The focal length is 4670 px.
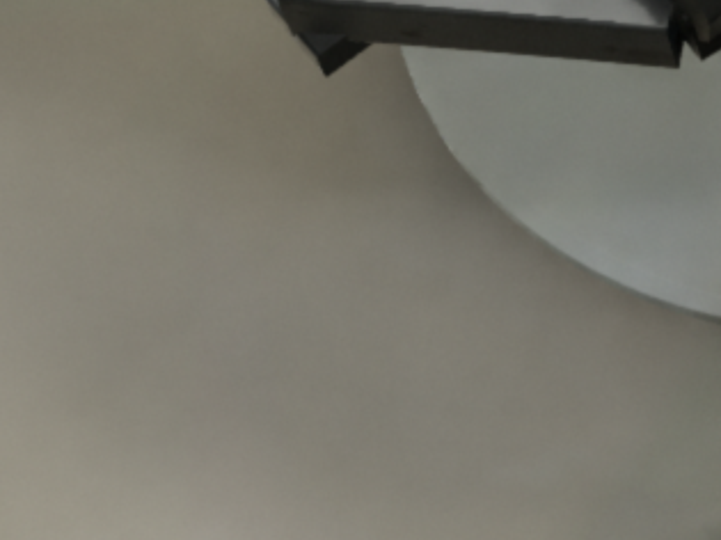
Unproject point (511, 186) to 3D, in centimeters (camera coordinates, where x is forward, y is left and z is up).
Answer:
(282.4, -9.1, 5.1)

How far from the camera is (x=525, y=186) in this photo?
2821 millimetres

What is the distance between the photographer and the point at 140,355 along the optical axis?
2.84 m

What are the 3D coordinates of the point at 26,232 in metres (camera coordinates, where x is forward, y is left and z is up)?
(2.893, 0.207, 0.023)

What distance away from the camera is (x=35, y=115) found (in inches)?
115.36

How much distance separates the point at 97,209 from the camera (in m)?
2.89

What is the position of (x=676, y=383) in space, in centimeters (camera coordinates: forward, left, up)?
(276.2, -18.7, -6.7)

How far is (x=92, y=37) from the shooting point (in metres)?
2.95

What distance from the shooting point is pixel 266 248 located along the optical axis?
9.368 feet

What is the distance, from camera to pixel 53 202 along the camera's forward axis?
289.9 centimetres

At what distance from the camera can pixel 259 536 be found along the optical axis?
2.77m

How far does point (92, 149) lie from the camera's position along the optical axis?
291.1 centimetres
